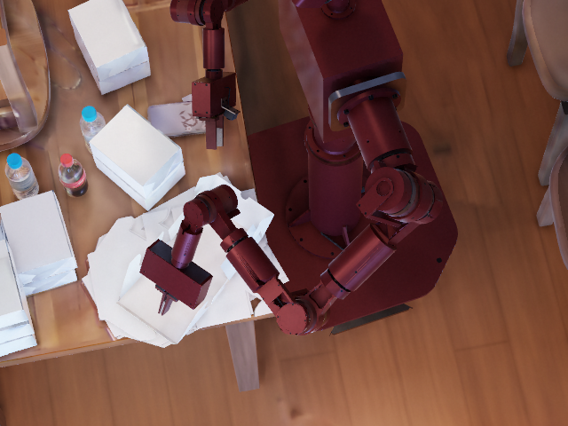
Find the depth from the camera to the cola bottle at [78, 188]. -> Somewhere near 3.63 meters.
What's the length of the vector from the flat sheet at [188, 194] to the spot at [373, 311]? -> 0.68 meters or so.
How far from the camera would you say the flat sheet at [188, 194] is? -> 3.68 meters, roughly.
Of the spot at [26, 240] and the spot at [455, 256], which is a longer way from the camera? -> The spot at [455, 256] is the more distant one.
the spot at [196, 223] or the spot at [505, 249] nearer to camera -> The spot at [196, 223] sits closer.
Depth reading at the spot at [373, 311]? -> Its depth is about 4.12 meters.
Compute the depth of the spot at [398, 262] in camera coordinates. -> The depth is 4.17 meters.
